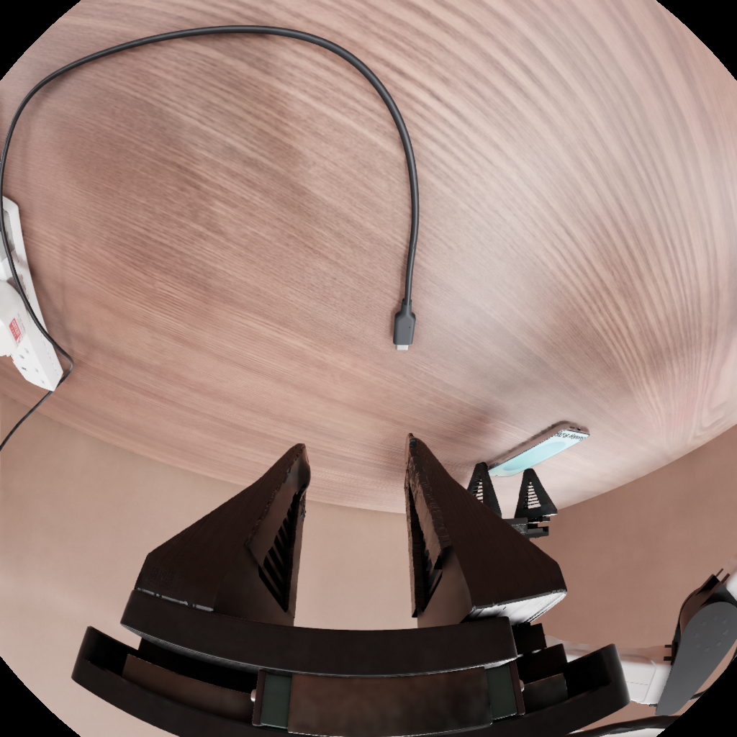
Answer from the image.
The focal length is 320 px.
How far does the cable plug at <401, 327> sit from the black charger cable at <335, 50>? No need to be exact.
6 in

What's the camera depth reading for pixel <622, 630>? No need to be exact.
17 in

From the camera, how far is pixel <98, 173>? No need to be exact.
4 in

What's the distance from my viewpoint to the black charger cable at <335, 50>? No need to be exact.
3 in

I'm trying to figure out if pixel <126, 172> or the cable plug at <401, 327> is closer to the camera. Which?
Pixel <126, 172>

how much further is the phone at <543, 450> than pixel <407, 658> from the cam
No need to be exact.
12 in

